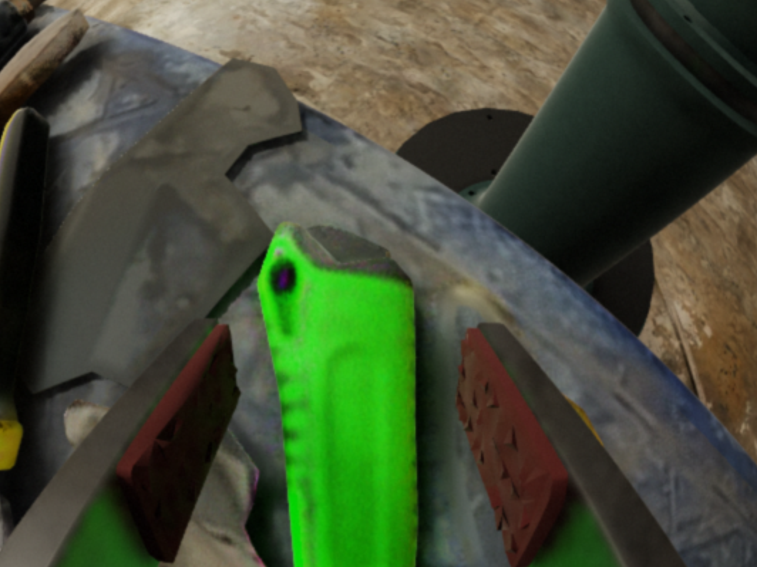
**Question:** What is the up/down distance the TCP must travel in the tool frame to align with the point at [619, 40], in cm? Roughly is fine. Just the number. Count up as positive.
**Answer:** 13

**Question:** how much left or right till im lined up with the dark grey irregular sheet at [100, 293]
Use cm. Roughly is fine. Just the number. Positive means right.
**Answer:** -7

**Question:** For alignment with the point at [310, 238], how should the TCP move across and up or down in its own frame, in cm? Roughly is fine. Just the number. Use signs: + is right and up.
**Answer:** (-1, 2)

